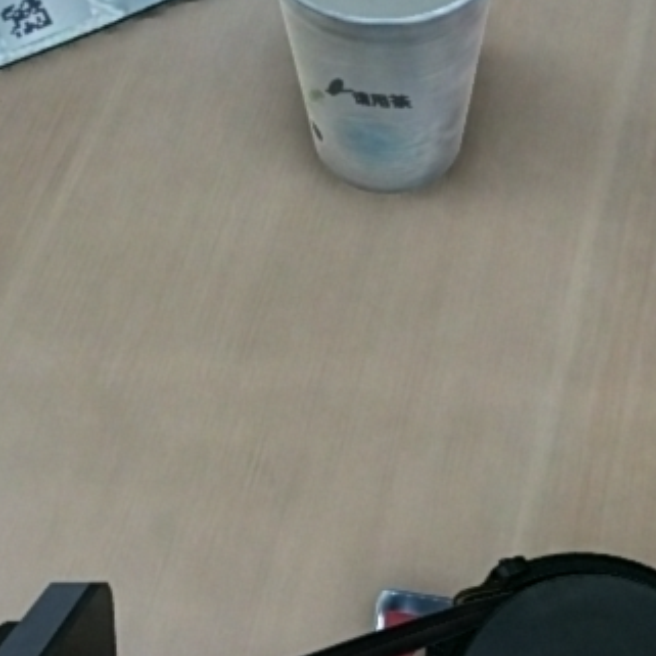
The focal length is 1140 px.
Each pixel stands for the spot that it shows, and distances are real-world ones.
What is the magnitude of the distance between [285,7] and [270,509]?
15.2cm

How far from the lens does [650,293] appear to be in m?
0.379

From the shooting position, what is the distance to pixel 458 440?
14.05 inches

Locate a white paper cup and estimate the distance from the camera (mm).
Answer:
(383, 97), 353 mm

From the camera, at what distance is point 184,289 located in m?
0.390

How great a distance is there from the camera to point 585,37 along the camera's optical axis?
43.6 centimetres

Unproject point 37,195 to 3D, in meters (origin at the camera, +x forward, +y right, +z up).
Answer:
(0.413, -0.103, 0.047)

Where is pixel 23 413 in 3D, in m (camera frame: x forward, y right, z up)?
(0.371, -0.097, -0.027)

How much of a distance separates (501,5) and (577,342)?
15.2 centimetres

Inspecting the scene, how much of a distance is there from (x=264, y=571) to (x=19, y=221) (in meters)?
0.157

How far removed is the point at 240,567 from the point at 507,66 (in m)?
0.215

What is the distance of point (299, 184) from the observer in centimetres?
40.9

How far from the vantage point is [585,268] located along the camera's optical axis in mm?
385

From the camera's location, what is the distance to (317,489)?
0.352 metres

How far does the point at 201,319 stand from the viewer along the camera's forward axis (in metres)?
0.384
